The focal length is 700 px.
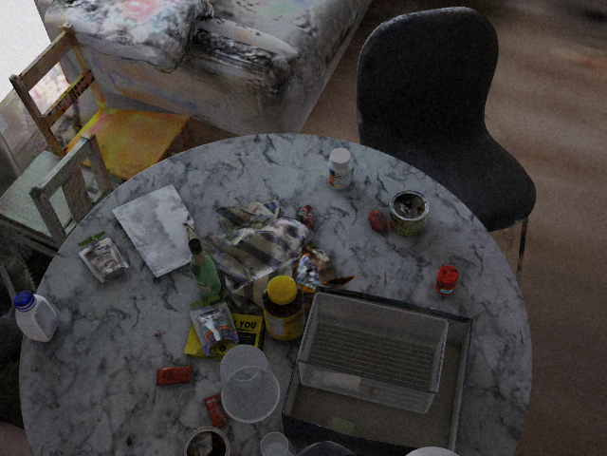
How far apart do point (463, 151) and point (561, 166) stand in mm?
701

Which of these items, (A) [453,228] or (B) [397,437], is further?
(A) [453,228]

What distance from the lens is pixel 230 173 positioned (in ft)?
5.488

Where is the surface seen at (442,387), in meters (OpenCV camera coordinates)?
(0.272, 0.311, 1.361)

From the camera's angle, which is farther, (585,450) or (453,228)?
(585,450)

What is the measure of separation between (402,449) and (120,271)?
28.06 inches

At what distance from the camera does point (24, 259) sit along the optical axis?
94.61 inches

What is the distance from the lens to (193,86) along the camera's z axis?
245.0cm

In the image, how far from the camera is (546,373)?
215.6 centimetres

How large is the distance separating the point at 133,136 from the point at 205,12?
0.495m

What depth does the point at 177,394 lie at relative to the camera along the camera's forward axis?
1.365 m

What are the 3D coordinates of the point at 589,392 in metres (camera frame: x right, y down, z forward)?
(0.871, 0.501, 2.119)

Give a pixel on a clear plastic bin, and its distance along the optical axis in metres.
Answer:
(377, 358), 1.393 metres

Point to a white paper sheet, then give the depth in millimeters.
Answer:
[157, 218], 1588 millimeters

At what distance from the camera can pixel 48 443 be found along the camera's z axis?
1.317m

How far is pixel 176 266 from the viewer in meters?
1.518

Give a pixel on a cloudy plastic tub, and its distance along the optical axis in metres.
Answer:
(251, 402), 1.270 metres

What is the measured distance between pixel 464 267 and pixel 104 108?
5.040ft

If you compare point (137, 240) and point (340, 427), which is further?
point (137, 240)

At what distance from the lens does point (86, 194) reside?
84.59 inches
